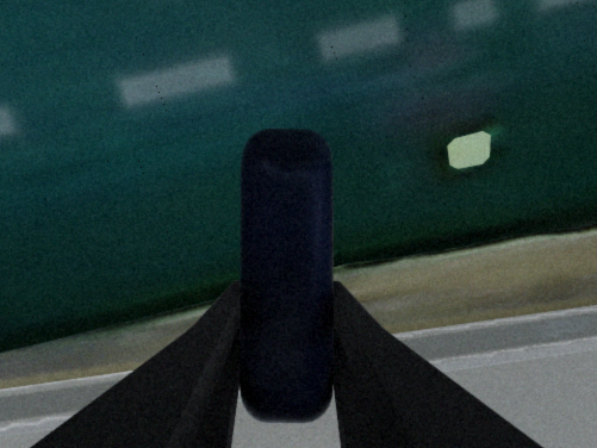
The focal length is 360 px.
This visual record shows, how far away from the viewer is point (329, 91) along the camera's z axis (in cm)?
20.1

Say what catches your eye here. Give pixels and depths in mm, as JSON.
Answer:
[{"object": "dark navy case", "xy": [281, 206], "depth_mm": 98}]

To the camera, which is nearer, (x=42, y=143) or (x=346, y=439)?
(x=346, y=439)

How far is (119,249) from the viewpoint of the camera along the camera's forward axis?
0.199 metres

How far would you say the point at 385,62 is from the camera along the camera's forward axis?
202mm

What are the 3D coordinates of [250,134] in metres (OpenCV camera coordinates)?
(-0.027, -0.050, 0.201)

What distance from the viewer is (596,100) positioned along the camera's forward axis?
205 millimetres

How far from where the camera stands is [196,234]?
0.657 feet

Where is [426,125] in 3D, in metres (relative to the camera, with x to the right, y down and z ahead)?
(0.072, -0.056, 0.203)

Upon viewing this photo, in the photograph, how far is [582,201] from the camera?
0.673ft

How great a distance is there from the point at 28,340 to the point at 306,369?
7.25 inches

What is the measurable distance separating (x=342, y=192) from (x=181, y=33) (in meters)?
0.125

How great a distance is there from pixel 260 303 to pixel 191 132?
13.5 cm

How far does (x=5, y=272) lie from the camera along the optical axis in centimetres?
19.8

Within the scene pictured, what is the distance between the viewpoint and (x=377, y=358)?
6.8 cm

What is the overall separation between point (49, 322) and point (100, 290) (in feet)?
0.109

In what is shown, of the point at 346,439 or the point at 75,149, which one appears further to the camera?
the point at 75,149
